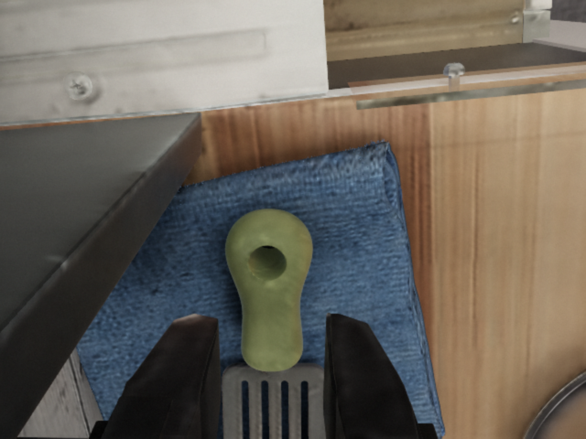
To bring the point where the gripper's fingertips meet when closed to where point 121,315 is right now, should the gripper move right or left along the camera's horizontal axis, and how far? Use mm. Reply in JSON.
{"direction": "left", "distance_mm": 47}

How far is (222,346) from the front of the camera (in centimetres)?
18.4

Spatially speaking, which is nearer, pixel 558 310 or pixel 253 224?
pixel 253 224

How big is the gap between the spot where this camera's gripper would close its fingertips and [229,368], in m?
0.034

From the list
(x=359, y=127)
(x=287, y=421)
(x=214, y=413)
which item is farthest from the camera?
(x=287, y=421)

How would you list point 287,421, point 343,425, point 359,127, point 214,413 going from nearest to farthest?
point 343,425, point 214,413, point 359,127, point 287,421

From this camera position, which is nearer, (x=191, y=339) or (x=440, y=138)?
(x=191, y=339)

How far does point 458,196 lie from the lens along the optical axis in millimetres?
172

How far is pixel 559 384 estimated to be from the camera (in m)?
0.194

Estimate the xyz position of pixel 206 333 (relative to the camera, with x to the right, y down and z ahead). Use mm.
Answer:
(-21, 27, 142)

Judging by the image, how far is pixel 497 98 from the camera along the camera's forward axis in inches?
6.40

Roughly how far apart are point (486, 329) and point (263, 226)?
84 mm

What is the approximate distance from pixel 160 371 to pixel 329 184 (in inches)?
2.59

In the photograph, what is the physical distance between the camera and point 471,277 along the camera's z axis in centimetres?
18.2

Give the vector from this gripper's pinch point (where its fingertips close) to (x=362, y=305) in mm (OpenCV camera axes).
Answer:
(26, -9, 23)

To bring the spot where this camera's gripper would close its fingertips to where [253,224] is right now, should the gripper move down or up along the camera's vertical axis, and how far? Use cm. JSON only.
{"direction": "up", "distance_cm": 3.3}

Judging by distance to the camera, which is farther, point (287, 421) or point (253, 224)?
point (287, 421)

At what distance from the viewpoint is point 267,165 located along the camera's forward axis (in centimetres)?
16.5

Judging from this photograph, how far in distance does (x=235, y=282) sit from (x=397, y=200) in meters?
0.050

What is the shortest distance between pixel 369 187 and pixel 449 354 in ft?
0.223

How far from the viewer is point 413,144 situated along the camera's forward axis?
16.7cm

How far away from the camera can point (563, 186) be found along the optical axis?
17.1 cm

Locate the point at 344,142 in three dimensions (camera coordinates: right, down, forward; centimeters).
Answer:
(1.5, -2.2, 16.7)

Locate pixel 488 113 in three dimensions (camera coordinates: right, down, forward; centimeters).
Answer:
(5.4, -2.9, 16.4)

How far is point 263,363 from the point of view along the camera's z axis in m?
0.164

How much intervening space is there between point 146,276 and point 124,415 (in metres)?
0.067
